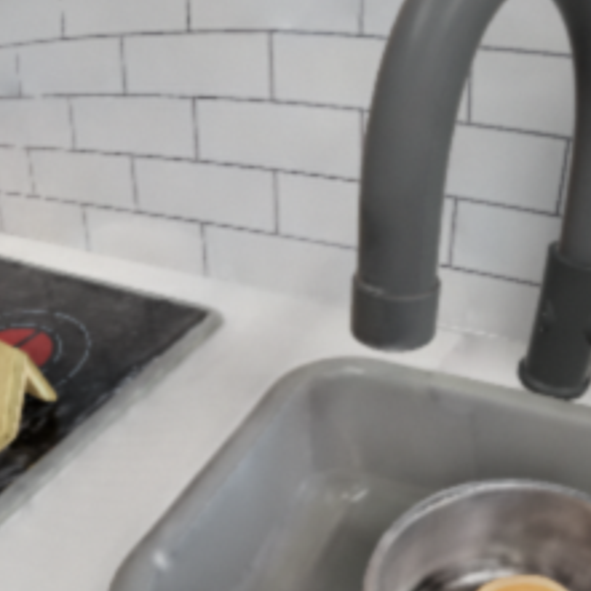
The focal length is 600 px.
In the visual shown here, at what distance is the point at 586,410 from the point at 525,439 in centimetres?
3.1

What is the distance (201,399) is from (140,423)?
30 millimetres

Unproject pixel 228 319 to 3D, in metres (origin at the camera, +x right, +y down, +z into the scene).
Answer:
(-0.036, 0.013, 0.321)

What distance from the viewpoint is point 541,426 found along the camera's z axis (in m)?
0.242

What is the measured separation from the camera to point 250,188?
32.6cm

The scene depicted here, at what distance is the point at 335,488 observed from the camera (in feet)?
0.955

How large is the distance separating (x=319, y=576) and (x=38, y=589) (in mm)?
125

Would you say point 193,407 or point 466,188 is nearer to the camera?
point 193,407

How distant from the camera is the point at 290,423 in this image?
0.837 ft

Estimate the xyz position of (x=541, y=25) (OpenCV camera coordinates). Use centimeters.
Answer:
(10.8, -11.7, 22.7)

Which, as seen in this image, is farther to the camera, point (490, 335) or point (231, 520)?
point (490, 335)

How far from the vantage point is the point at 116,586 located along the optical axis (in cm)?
16.3

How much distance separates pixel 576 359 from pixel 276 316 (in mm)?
157

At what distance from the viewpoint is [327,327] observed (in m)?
0.313

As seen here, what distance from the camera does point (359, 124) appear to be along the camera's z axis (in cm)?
28.4

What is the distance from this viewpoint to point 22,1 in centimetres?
33.5
